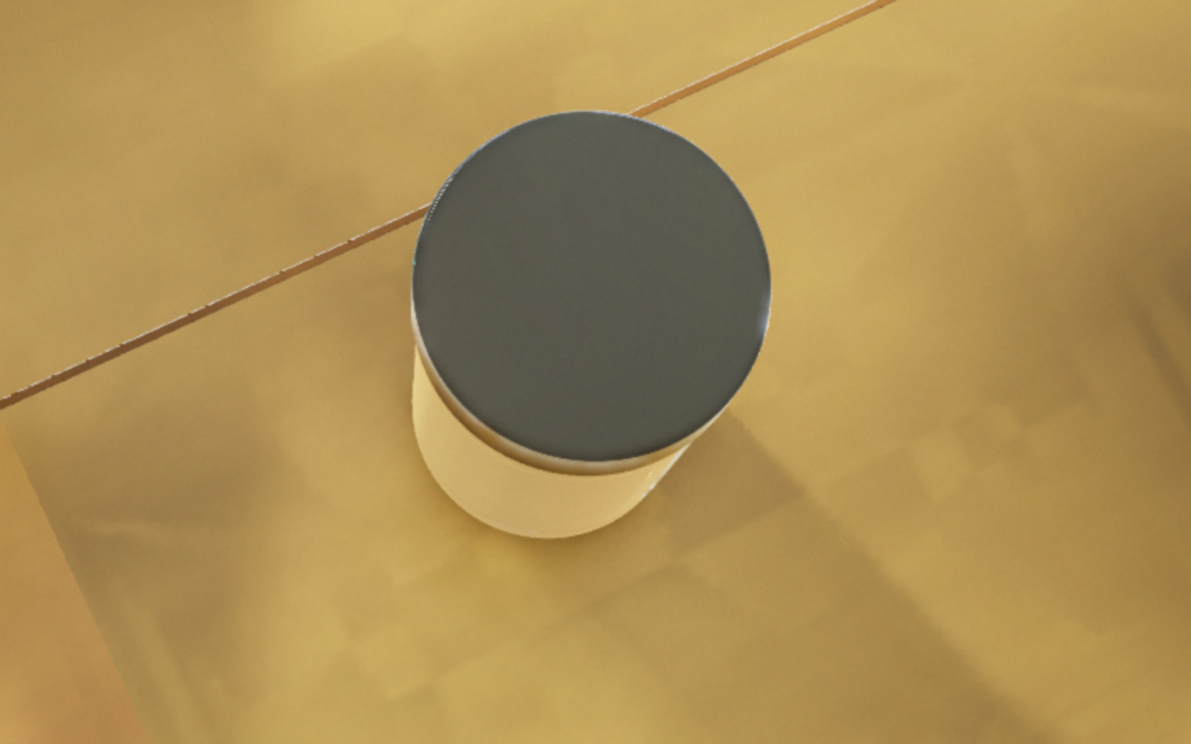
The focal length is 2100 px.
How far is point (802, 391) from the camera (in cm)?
34.4
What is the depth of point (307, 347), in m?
0.338
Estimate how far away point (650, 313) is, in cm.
25.5
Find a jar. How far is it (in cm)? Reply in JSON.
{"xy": [540, 326], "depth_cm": 25.3}
